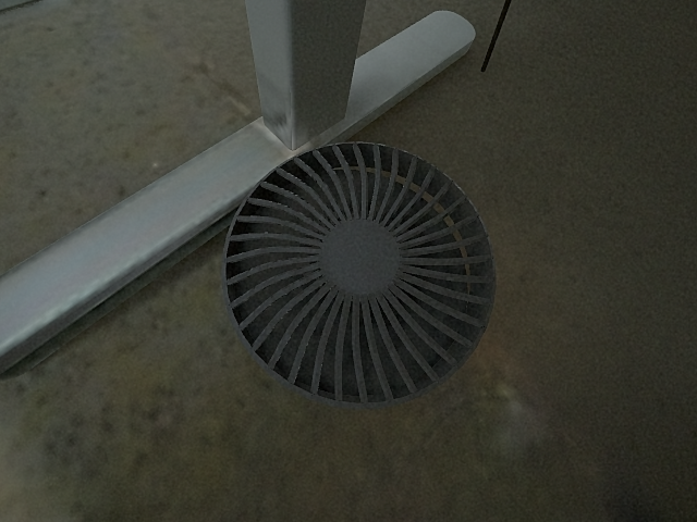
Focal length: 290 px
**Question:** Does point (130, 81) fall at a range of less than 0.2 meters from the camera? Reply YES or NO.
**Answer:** NO

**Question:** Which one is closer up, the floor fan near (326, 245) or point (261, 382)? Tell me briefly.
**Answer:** The floor fan near (326, 245), by the look of it.

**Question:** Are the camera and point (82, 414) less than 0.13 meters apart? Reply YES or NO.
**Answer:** NO

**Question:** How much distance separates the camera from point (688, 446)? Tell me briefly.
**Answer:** 0.290 meters.

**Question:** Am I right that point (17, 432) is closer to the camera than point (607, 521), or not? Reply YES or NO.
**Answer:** YES

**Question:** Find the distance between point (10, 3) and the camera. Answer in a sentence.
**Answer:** Its depth is about 0.334 meters.

